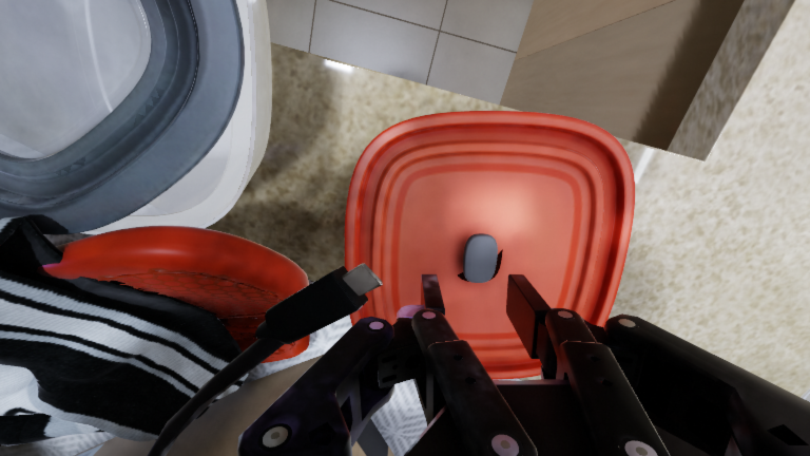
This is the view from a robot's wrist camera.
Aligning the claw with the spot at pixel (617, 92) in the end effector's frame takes 0.227 m to the right and 0.124 m up.
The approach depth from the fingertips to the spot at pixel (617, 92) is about 0.294 m.
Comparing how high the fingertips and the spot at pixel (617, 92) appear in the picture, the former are lower.
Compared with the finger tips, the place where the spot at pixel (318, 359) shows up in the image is lower.
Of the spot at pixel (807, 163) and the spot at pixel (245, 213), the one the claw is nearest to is the spot at pixel (245, 213).
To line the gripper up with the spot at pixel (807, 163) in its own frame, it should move 0.248 m to the right and 0.056 m up.
